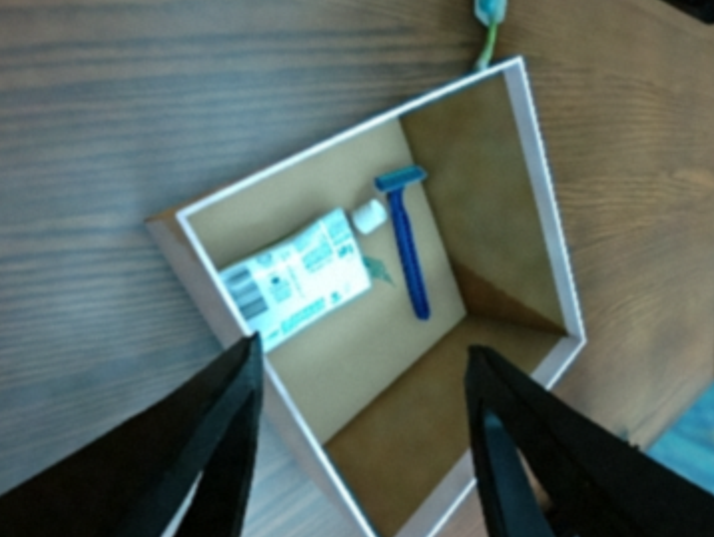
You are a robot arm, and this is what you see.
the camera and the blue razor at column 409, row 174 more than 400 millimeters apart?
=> No.
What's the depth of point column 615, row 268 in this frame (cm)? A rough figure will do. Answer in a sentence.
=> The distance from the camera to point column 615, row 268 is 49 centimeters.
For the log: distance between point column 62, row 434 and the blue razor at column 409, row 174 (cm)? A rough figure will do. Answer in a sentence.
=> The actual distance between point column 62, row 434 and the blue razor at column 409, row 174 is close to 24 centimeters.
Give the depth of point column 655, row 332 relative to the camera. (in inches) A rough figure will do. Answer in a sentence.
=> The distance from the camera to point column 655, row 332 is 23 inches.
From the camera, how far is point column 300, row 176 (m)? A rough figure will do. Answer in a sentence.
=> Point column 300, row 176 is at a depth of 0.24 meters.
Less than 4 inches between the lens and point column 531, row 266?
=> No.
